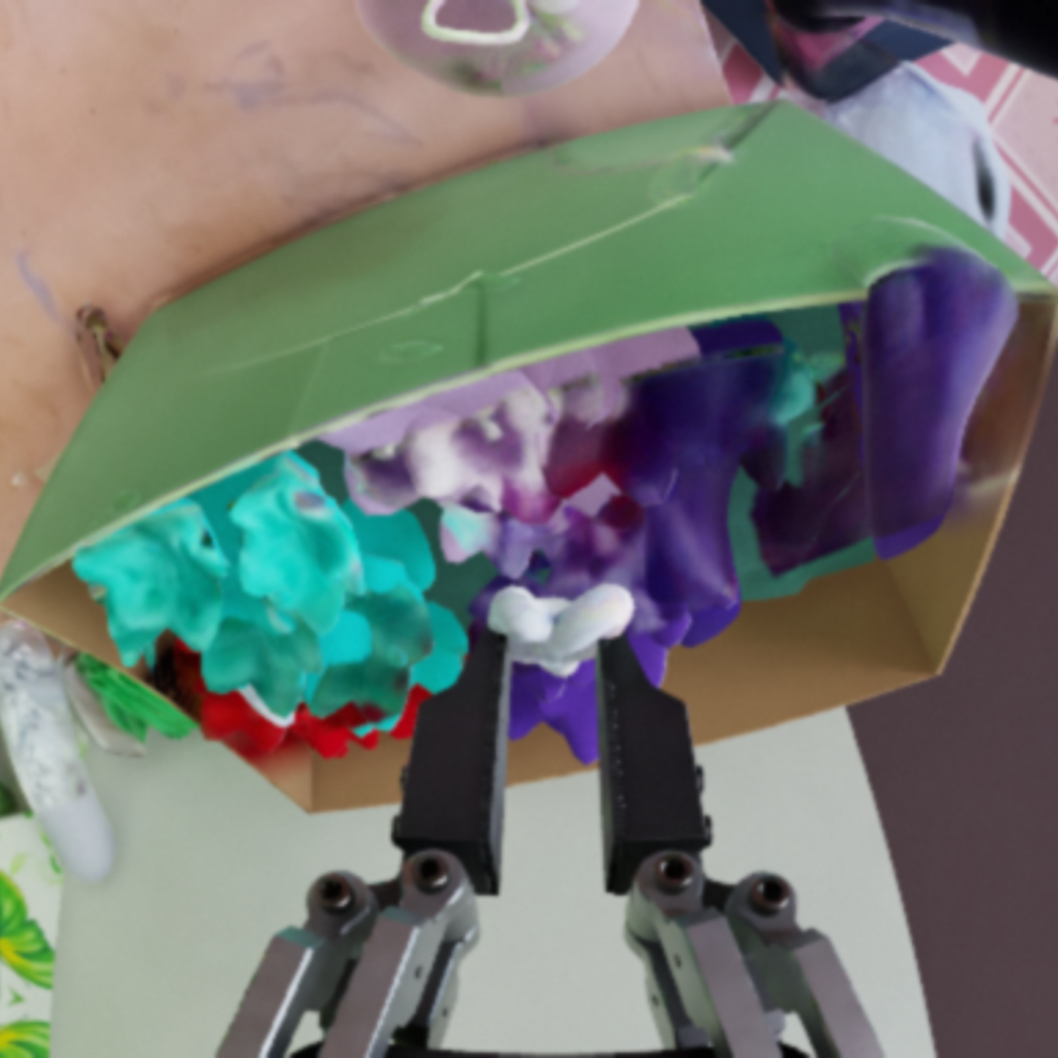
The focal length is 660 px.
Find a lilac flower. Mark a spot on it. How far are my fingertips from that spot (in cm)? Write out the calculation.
Where the fingertips would meet: at (553, 610), depth ≈ 13.9 cm
Lilac flower: at (442, 442), depth ≈ 13.0 cm
Forward = object depth − fingertip depth = 13.0 − 13.9 = -0.9 cm
Right of the fingertips ≈ -2.2 cm
Down from the fingertips ≈ -3.5 cm
Distance = √(forward² + right² + down²) = √((-0.9)² + (-2.2)² + (-3.5)²) = 4.2 cm
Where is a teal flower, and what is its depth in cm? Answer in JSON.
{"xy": [139, 568], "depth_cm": 12.2}
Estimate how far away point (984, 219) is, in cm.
57.4
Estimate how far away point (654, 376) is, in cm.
13.0
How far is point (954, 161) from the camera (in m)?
0.524
